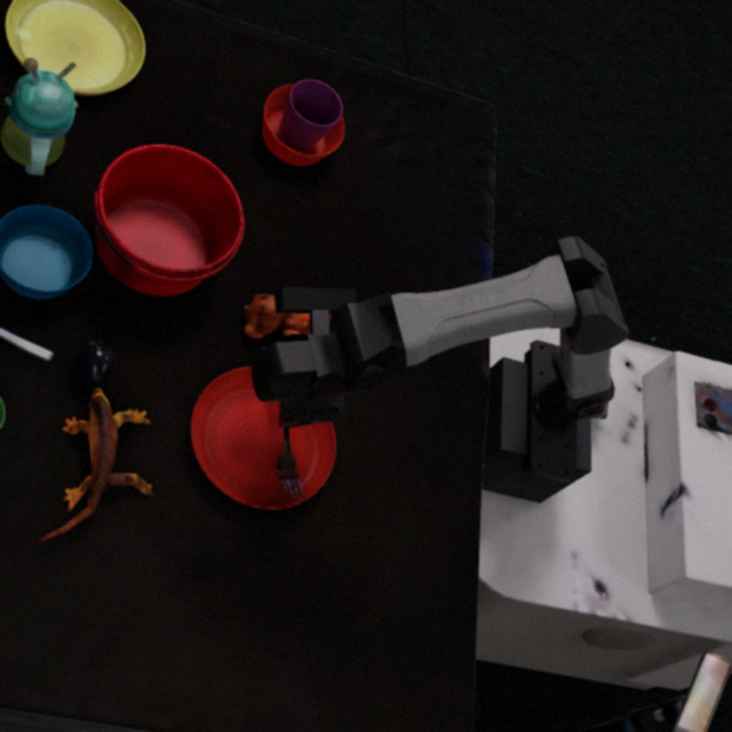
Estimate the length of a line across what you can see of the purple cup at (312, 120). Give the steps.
True span: about 7.0 cm
Edge pixels: (288, 98), (326, 133)
Apparent span = sqrt((326 - 288)^2 + (133 - 98)^2) = 52 px
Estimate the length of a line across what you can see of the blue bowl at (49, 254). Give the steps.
True span: about 11.5 cm
Edge pixels: (46, 206), (46, 299)
Apparent span = 299 - 206 = 93 px
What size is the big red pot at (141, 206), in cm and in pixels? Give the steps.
True span: about 18.5 cm
Edge pixels: (169, 145), (169, 296)
Apparent span = 296 - 145 = 151 px
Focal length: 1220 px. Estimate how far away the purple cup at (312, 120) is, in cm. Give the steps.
Distance = focal length * true span / apparent span = 1220 * 7.0 / 52 = 164.2 cm
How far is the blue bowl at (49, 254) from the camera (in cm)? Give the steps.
Distance = focal length * true span / apparent span = 1220 * 11.5 / 93 = 150.9 cm
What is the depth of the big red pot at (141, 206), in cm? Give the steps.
Distance = focal length * true span / apparent span = 1220 * 18.5 / 151 = 149.5 cm
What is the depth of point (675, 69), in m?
2.973
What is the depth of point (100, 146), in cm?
157.6
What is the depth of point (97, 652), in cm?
131.3
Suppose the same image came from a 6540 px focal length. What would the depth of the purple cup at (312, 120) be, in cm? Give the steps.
Distance = focal length * true span / apparent span = 6540 * 7.0 / 52 = 880.4 cm
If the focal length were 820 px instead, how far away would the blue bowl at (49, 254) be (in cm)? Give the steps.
Distance = focal length * true span / apparent span = 820 * 11.5 / 93 = 101.4 cm
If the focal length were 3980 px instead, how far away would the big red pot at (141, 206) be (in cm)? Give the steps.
Distance = focal length * true span / apparent span = 3980 * 18.5 / 151 = 487.6 cm
